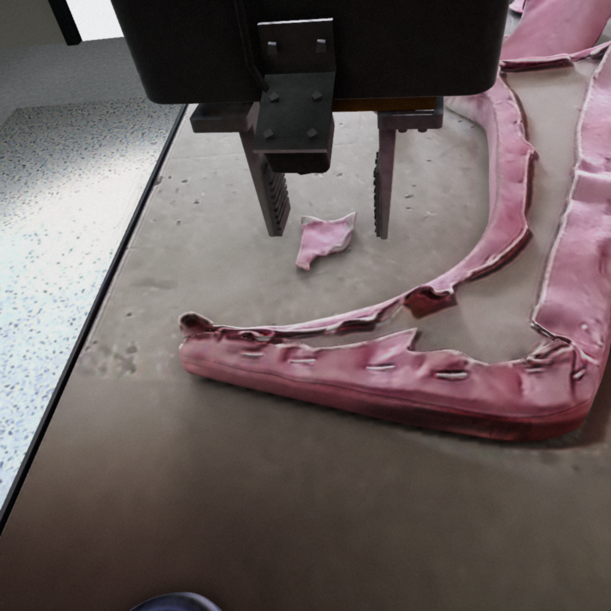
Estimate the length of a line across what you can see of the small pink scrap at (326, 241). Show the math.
Physical size ≈ 2.7 cm
Edge pixels: (301, 238), (350, 244)
Size in the image = √((350 − 301)² + (244 − 238)²) = 49 px
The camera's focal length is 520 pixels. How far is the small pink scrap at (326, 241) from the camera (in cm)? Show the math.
Distance = focal length × physical size / size in the image = 520 × 2.7 / 49 = 28.7 cm
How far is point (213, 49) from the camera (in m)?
0.20
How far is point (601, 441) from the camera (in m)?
0.19
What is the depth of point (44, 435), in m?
0.22
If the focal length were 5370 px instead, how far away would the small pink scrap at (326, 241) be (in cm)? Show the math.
Distance = focal length × physical size / size in the image = 5370 × 2.7 / 49 = 295.9 cm
